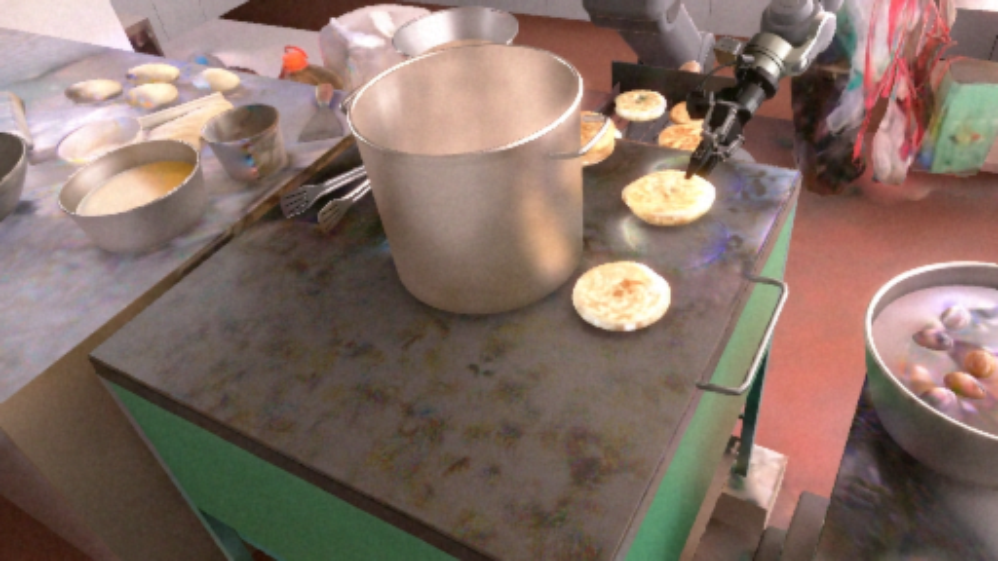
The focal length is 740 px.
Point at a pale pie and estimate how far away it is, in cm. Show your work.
Pixel: (696, 197)
Endpoints: (623, 198), (712, 198)
Apparent span = 712 - 623 = 89 px
True span: about 12.7 cm
Distance = focal length * true span / apparent span = 740 * 12.7 / 89 = 105.6 cm
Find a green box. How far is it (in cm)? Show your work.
Pixel: (959, 102)
Endpoints: (952, 173), (961, 56)
Apparent span = sqrt((961 - 952)^2 + (173 - 56)^2) = 117 px
True span: about 34.3 cm
Distance = focal length * true span / apparent span = 740 * 34.3 / 117 = 216.9 cm
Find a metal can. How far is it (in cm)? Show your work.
Pixel: (240, 133)
Endpoints: (210, 149), (282, 137)
Apparent span = sqrt((282 - 210)^2 + (149 - 137)^2) = 73 px
True span: about 12.4 cm
Distance = focal length * true span / apparent span = 740 * 12.4 / 73 = 125.7 cm
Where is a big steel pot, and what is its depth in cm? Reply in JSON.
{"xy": [509, 228], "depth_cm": 88.1}
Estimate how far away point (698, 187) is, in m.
1.084
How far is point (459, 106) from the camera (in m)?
1.071
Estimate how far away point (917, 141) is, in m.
2.300
